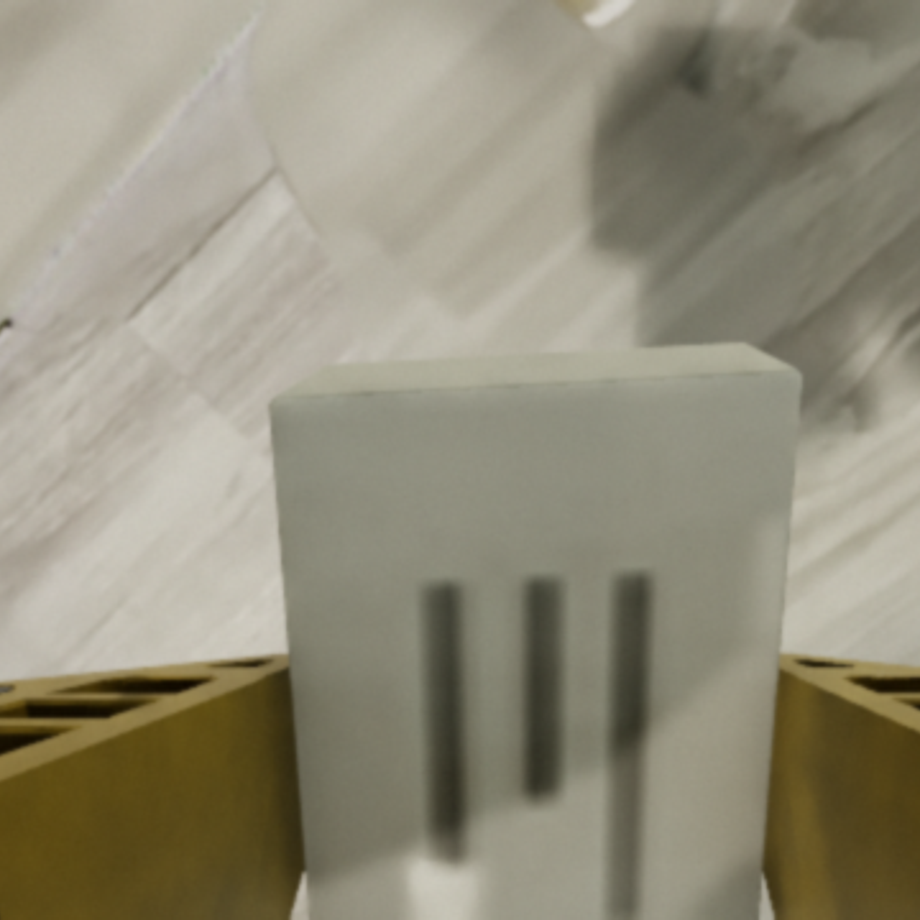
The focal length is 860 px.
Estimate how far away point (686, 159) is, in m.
0.318
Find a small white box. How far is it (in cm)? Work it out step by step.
Pixel: (596, 734)
Edge pixels: (286, 631), (781, 631)
Size in pixels = 781 − 286 = 495 px
Actual size ≈ 5.0 cm
Distance = focal length × actual size ÷ size in pixels = 860 × 5.0 ÷ 495 = 8.7 cm
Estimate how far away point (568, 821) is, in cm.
9.2
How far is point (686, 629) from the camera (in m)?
0.086
